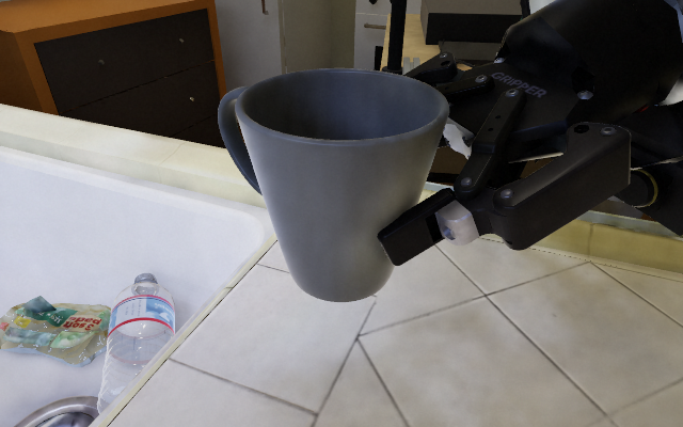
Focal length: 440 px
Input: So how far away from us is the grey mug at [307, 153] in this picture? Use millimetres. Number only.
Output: 160
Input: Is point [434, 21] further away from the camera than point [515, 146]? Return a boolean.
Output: True
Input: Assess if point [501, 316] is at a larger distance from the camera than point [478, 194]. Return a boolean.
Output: True
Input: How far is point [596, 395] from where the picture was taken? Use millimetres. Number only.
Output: 263
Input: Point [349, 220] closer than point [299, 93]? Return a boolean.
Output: True
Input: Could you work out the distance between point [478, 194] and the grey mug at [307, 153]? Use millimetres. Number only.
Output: 75
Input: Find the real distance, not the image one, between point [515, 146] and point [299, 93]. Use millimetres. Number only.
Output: 111
